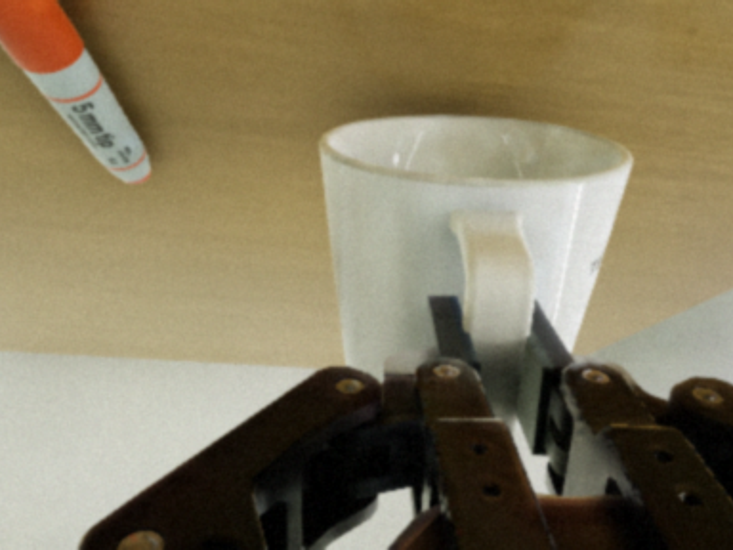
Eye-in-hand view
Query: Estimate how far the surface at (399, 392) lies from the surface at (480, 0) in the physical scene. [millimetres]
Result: 132 millimetres
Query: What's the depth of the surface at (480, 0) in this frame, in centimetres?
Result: It's roughly 20.0 centimetres from the lens.
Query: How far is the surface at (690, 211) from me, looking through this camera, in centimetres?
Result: About 33.4 centimetres.
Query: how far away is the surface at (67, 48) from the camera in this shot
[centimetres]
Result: I'd estimate 20.1 centimetres.
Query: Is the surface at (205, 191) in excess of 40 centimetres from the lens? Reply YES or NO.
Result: NO
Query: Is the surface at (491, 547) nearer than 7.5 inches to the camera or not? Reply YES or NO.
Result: YES
